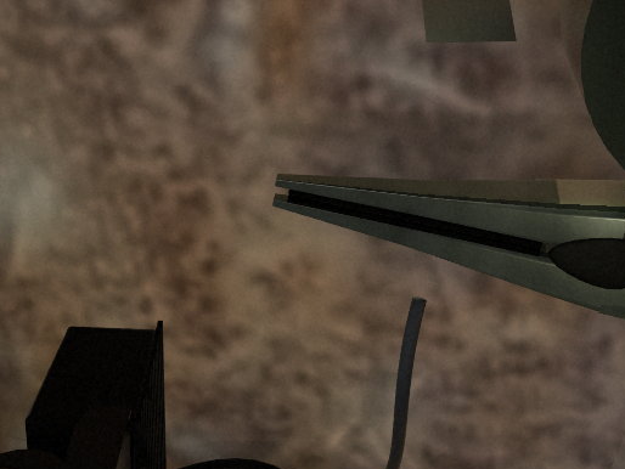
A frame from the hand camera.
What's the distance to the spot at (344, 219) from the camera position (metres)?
~0.154m.

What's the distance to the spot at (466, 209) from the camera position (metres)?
~0.150m.

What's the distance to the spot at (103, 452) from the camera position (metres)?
~0.083m.

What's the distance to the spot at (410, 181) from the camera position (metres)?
~0.154m.

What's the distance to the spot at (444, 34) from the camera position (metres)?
~0.126m.

